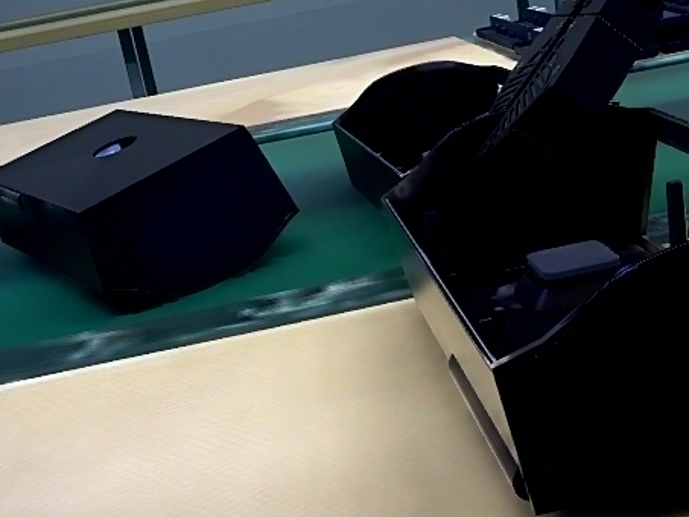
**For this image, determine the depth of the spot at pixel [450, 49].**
124.5 cm

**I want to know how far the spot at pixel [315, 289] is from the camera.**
52.0 cm

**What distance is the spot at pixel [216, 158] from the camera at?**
56.9 cm

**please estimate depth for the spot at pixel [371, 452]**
35.2 cm

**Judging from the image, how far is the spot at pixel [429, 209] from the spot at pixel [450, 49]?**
84.1 cm

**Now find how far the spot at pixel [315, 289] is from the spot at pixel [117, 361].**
10.8 cm

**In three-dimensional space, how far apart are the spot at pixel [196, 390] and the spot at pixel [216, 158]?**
18.2 cm

